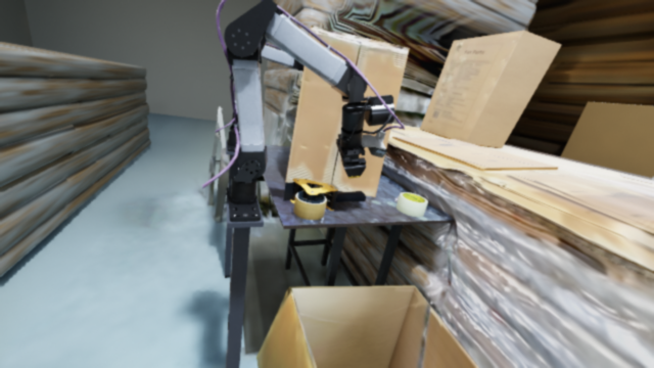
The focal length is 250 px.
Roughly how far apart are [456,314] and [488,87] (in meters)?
1.039

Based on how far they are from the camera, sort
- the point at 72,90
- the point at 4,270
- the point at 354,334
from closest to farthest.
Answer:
the point at 354,334
the point at 4,270
the point at 72,90

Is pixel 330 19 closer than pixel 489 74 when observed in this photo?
No

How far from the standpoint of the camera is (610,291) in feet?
1.604

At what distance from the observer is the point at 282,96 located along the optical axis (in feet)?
5.783

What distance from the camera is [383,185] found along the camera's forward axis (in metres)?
1.078

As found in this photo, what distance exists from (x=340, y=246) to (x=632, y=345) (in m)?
0.689

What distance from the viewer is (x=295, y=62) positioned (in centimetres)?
115.8

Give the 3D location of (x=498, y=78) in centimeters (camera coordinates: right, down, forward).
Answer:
(80.6, -49.8, 116.7)

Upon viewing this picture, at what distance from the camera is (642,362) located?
458 mm

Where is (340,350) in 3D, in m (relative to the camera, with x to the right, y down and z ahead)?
(0.049, 0.594, 0.886)

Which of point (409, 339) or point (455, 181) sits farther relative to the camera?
point (409, 339)

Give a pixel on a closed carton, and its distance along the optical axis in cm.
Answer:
(497, 87), 118.0 cm

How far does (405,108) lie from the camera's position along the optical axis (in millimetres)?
1694

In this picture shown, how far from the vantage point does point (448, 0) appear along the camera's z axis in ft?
5.072

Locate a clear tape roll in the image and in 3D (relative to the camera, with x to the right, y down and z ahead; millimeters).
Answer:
[414,205], at (282, 71, 801)

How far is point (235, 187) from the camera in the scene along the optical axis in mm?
610

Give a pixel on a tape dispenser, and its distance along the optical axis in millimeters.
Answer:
(291, 190), 746 millimeters

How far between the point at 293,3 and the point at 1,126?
5.005 feet

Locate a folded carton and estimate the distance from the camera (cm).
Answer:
(506,163), 87.1 cm

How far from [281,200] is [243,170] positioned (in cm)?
19.5
